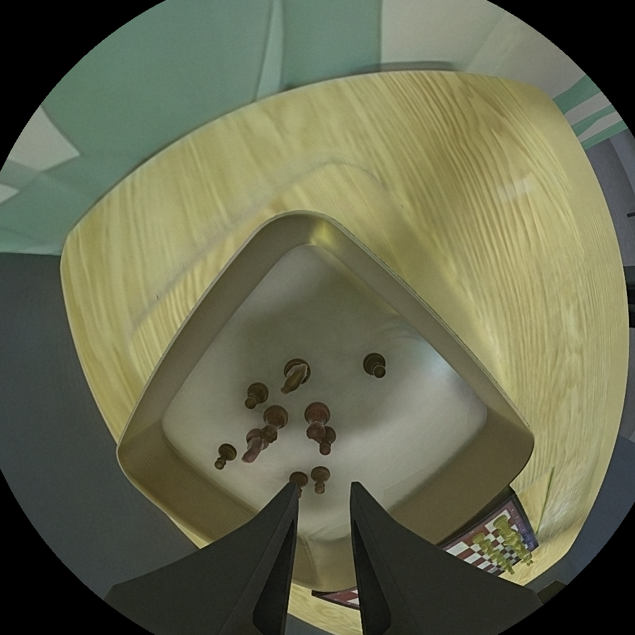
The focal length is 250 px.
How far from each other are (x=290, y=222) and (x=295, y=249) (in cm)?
4.3

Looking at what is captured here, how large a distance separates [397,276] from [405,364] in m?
0.071

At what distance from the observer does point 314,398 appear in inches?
5.55

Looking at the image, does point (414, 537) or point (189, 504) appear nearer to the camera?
point (414, 537)

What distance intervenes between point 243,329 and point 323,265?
5.9cm

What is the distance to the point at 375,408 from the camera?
0.460ft

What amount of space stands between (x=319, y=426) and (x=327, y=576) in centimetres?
14.5

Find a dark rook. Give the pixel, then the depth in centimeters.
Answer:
(319, 412), 13.3 centimeters

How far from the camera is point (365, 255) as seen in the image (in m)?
0.087

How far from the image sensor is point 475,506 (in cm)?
9.5

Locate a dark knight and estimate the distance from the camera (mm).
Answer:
(254, 440), 131 mm

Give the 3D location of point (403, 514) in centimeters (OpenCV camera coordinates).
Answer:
(6.3, 14.8, 13.5)

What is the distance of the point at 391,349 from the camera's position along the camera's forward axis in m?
0.137

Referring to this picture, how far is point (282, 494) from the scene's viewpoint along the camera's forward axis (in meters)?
0.065

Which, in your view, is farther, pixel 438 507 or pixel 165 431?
pixel 165 431

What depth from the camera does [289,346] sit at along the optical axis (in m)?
0.139

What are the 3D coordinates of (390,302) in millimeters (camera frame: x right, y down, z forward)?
(38, -8, 126)

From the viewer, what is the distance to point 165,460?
13.2cm
